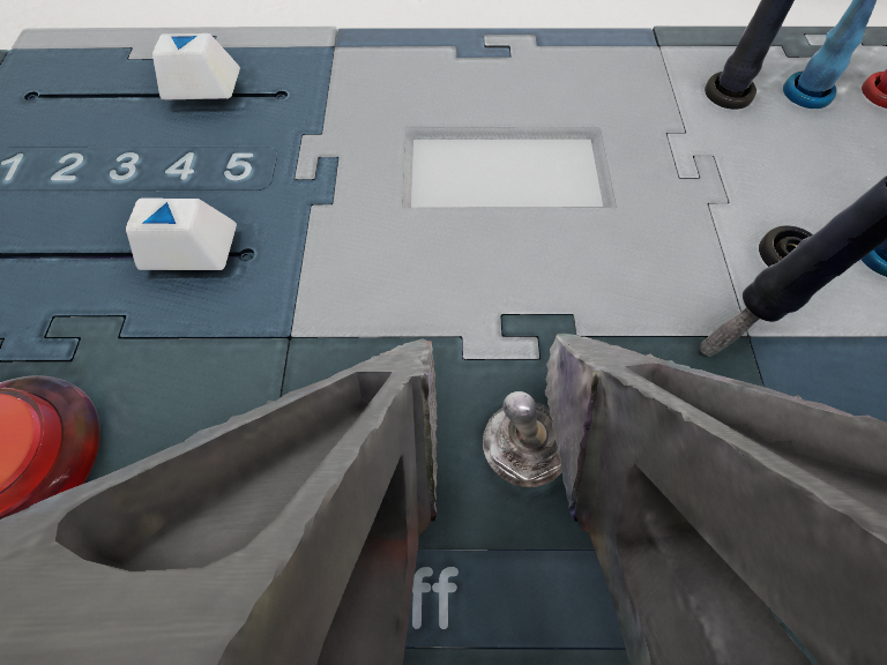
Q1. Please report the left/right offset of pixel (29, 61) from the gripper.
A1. 133 millimeters left

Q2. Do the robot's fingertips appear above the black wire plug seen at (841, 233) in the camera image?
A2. no

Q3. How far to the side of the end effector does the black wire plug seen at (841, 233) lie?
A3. 53 millimeters right

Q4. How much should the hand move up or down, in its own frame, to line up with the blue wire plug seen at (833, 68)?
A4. 45 millimeters up

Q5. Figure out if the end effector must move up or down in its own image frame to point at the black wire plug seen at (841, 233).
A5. up

